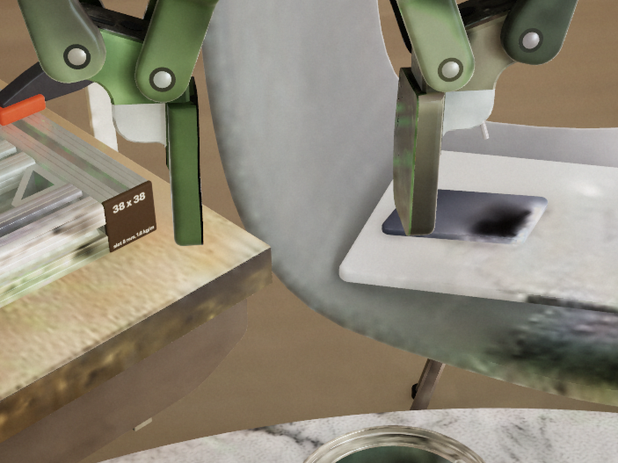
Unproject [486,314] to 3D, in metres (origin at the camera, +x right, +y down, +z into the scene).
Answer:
(0.166, 0.078, 1.155)

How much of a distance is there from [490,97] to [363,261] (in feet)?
2.92

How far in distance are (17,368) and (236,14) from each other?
0.44 metres

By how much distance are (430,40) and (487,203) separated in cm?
97.8

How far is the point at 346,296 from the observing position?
1152 mm

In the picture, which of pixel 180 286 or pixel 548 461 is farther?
pixel 180 286

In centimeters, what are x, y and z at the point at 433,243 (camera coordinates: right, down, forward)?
(12.1, 1.2, 119.7)

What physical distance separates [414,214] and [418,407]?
942 mm

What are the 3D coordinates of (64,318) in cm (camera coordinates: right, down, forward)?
(-14.4, 5.1, 73.3)

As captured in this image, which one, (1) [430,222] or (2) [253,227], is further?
(2) [253,227]

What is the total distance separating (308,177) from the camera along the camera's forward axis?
1.22 metres

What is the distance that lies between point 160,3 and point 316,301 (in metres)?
0.89

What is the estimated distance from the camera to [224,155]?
1.06 meters

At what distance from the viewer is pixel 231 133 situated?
1.04 m

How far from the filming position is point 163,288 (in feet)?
2.48

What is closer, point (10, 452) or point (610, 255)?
point (10, 452)

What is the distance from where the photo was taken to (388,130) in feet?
4.50

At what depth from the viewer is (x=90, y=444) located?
765 millimetres

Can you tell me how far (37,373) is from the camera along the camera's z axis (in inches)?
27.27

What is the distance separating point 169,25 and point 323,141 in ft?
3.30

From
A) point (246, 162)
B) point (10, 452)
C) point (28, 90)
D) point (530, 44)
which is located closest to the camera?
point (530, 44)

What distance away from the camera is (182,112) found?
10.95 inches

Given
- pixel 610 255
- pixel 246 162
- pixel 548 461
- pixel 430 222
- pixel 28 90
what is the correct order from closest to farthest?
pixel 430 222 < pixel 548 461 < pixel 28 90 < pixel 246 162 < pixel 610 255
